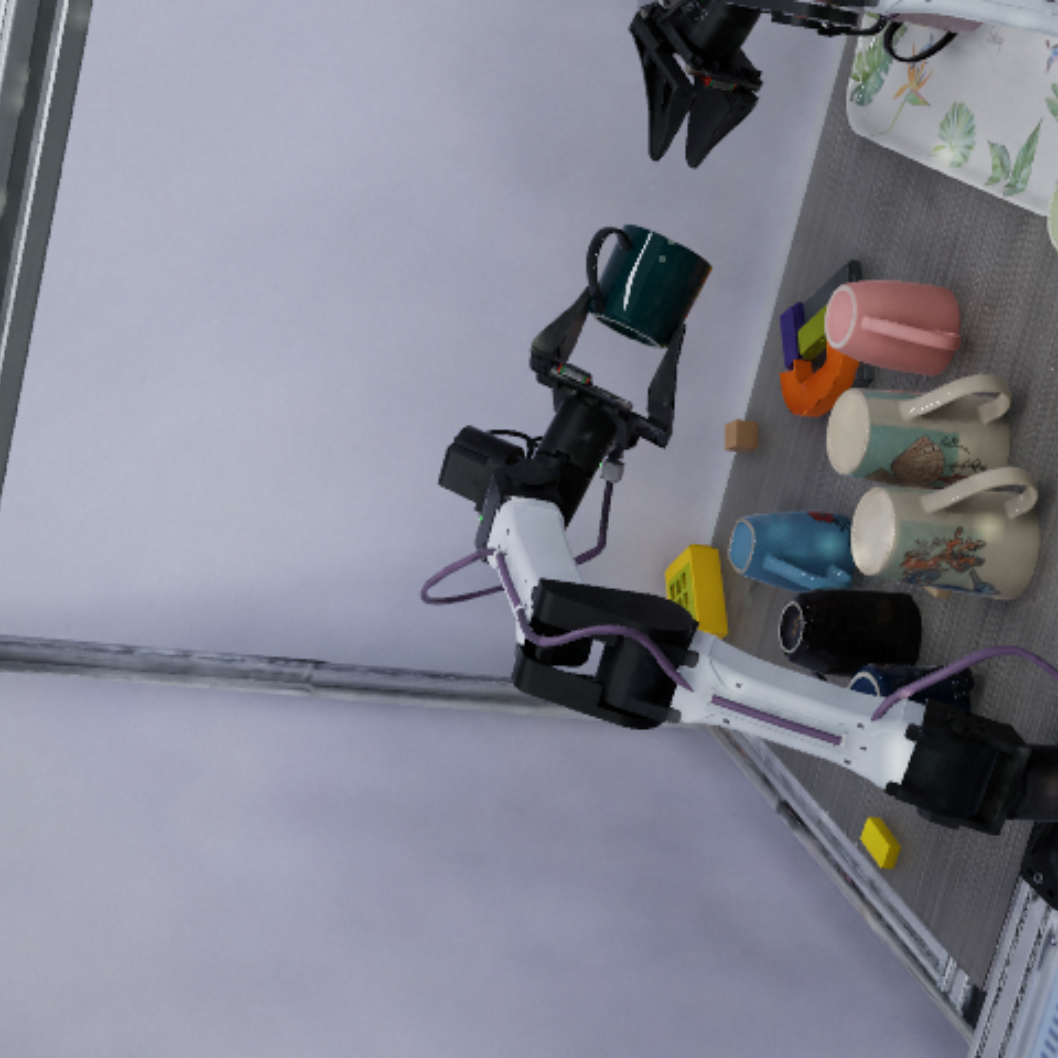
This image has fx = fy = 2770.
The true width of the dark green mug at (x=651, y=267) is 0.11 m.
